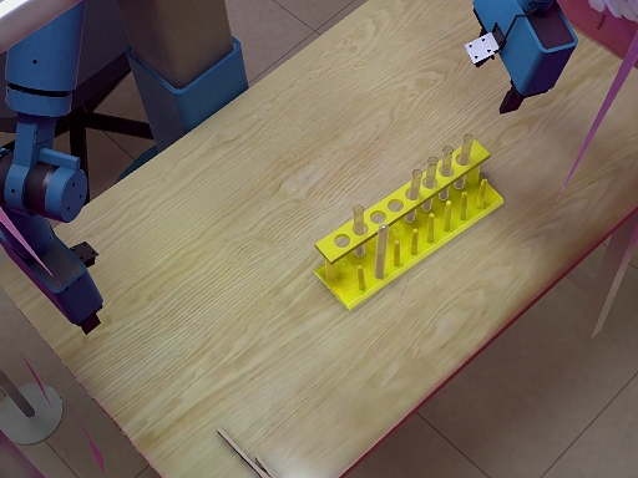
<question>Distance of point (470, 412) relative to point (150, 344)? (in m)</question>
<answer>0.92 m</answer>
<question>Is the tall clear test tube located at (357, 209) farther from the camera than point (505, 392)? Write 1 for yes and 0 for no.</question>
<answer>0</answer>
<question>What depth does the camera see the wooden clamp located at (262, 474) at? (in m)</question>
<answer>1.38 m</answer>
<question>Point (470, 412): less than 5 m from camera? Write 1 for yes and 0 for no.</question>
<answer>1</answer>
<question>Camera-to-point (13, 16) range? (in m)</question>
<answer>0.44 m</answer>
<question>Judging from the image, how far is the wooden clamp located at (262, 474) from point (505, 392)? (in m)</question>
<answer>0.96 m</answer>
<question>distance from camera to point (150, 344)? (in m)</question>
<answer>1.50 m</answer>
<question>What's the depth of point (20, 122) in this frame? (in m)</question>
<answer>1.01 m</answer>
